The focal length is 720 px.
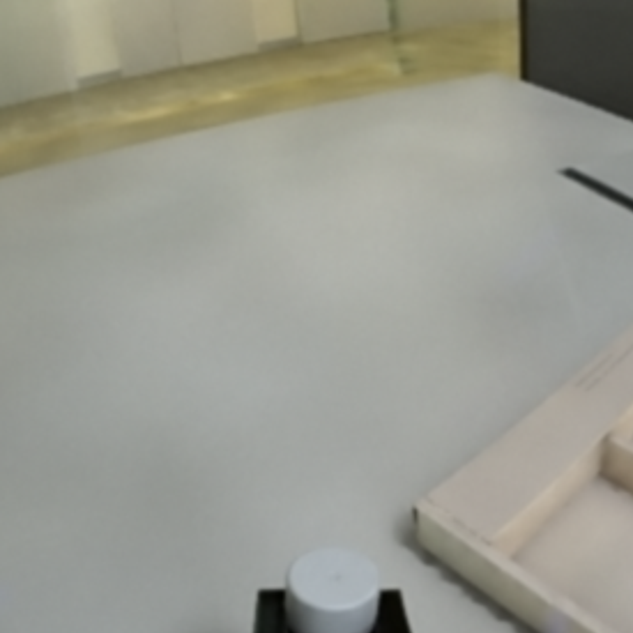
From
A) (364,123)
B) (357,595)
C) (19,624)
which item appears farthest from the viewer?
(364,123)

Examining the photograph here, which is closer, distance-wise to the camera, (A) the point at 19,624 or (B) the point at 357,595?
(B) the point at 357,595

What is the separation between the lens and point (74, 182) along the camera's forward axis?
712 mm

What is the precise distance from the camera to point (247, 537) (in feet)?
1.016

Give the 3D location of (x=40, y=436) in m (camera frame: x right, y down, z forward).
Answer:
(-0.153, 0.069, 0.376)

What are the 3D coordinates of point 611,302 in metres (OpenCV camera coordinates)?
(0.190, -0.006, 0.436)

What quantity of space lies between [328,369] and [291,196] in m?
0.256

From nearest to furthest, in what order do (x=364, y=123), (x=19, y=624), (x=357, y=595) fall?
(x=357, y=595), (x=19, y=624), (x=364, y=123)

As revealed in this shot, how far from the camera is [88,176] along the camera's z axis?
0.726 metres

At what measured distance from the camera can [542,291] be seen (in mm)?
457

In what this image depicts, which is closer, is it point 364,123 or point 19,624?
point 19,624

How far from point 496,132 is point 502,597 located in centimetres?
56.6

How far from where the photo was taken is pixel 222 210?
613 mm

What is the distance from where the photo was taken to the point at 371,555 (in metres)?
0.295

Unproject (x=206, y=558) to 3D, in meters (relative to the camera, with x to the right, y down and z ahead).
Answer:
(-0.048, 0.107, 0.301)

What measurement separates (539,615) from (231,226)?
41.6cm

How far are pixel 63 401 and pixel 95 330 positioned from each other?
2.99 inches

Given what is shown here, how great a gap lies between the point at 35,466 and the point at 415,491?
0.196 metres

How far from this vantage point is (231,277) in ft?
1.677

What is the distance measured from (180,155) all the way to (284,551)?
54.3cm

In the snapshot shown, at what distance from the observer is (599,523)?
29.1 centimetres

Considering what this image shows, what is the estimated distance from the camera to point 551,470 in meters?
0.288
